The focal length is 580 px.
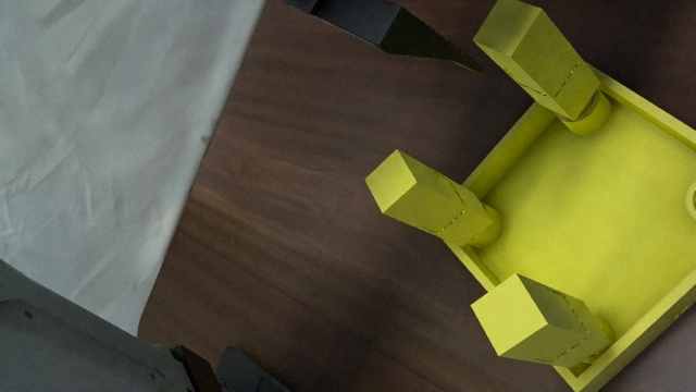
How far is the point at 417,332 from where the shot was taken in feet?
1.545

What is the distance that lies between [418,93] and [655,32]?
20.0cm

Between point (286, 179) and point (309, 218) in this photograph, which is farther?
point (286, 179)

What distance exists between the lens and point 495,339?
29.0 cm

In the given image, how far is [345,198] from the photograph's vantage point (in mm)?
564

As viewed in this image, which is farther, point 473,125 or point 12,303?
point 473,125

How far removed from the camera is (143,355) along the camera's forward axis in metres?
0.376

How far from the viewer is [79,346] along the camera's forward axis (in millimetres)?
321

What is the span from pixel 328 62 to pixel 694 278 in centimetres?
42.2

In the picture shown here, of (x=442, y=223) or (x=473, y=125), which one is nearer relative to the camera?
(x=442, y=223)

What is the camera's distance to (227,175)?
0.700 meters

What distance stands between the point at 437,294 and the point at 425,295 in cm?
1.1

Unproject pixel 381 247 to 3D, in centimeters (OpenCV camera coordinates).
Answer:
(3.0, 4.6, 51.9)

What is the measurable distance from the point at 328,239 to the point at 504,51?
0.289 m

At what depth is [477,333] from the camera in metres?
0.437

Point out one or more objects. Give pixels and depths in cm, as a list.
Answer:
- yellow table leg (522, 44): 31.9 cm

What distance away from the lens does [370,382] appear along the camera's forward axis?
0.486 metres

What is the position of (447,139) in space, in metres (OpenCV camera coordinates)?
(0.086, -0.049, 0.504)
